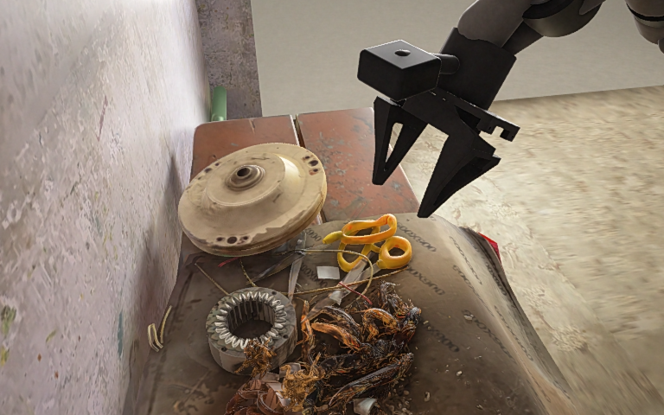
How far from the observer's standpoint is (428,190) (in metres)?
0.406

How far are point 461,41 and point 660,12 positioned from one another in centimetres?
19.9

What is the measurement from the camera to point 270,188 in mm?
631

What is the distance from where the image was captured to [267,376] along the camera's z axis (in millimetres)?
498

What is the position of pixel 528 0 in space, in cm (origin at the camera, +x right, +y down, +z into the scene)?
(13.5, -14.2, 34.4)

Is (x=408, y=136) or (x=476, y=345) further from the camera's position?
(x=476, y=345)

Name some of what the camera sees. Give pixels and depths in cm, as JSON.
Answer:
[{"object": "frayed wire tuft", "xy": [287, 391], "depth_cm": 34.6}, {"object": "cream fan motor casing", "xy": [214, 207], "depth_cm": 63.3}, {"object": "open yellow handled scissors", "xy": [386, 235], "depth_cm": 63.9}]

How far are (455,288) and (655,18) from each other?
1.092ft

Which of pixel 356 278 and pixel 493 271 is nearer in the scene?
pixel 356 278

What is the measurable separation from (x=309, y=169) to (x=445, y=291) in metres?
0.238

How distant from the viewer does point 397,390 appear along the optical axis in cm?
49.1

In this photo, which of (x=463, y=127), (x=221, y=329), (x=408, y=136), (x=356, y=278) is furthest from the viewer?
(x=356, y=278)

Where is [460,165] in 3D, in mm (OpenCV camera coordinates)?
(98, -32, 382)

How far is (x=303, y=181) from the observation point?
2.155 feet

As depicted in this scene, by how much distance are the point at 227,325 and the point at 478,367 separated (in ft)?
0.846

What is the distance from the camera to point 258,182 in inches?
25.24

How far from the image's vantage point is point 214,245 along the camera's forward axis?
23.82 inches

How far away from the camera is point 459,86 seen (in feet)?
1.256
